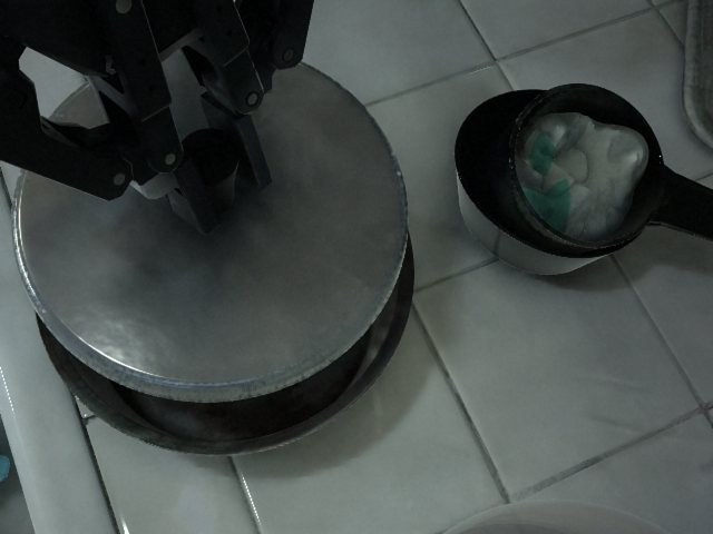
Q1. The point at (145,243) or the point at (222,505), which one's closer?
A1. point at (145,243)

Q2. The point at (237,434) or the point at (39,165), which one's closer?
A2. point at (39,165)

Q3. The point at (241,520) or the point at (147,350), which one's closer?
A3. point at (147,350)

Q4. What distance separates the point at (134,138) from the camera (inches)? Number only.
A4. 10.0

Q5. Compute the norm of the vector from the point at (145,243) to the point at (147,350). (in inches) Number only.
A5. 1.6

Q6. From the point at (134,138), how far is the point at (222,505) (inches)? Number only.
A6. 7.3

